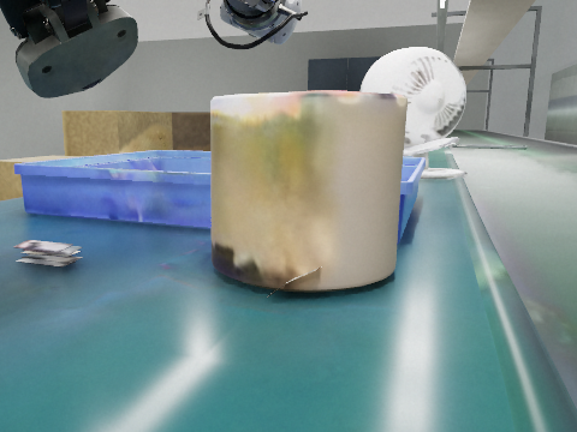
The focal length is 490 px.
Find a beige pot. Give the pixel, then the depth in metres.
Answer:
[311, 177], 0.228 metres

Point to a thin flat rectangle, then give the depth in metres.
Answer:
(42,245), 0.277 metres

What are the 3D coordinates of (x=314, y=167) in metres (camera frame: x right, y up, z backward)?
(0.012, 0.022, -0.227)

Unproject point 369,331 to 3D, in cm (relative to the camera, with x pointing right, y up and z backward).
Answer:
(3.2, -4.7, -20.1)

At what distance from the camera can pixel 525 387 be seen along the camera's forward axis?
0.522 ft

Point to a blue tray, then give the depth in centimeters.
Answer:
(49, 189), 41.5 centimeters

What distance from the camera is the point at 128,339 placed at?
18.7cm

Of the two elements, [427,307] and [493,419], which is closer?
[493,419]

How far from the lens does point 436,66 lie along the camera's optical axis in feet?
2.46

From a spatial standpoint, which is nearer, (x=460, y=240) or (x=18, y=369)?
(x=18, y=369)

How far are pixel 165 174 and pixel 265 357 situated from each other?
0.754 feet

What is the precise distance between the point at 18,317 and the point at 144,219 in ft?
0.63

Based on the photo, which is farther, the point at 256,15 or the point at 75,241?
the point at 256,15

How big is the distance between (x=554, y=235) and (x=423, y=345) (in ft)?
1.30

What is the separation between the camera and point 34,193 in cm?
42.1

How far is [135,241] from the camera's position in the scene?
13.30 inches

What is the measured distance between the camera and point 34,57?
21.3 centimetres

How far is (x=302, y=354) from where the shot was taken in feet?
0.59

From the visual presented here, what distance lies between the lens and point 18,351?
174 mm

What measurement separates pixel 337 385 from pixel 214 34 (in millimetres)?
551
